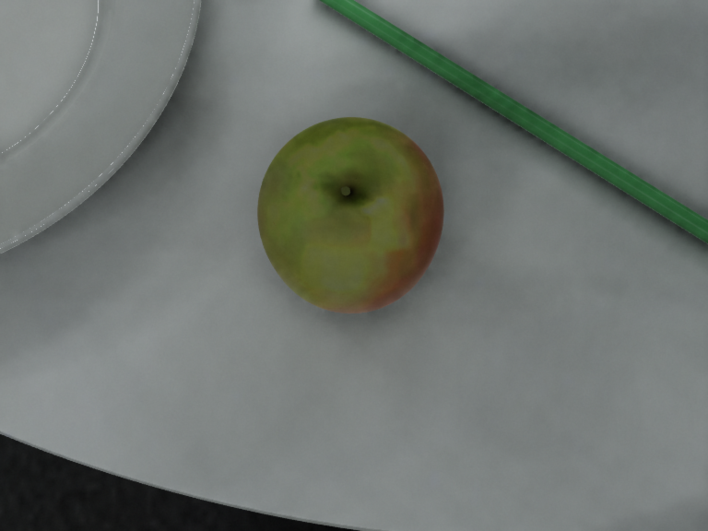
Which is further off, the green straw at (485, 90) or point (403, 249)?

the green straw at (485, 90)

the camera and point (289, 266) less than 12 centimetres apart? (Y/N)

N

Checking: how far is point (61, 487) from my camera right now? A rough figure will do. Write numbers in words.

one hundred three centimetres

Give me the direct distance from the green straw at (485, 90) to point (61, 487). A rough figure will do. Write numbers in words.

eighty-five centimetres

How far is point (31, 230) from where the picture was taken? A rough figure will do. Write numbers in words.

thirty-two centimetres

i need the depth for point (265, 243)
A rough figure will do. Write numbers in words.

thirty centimetres

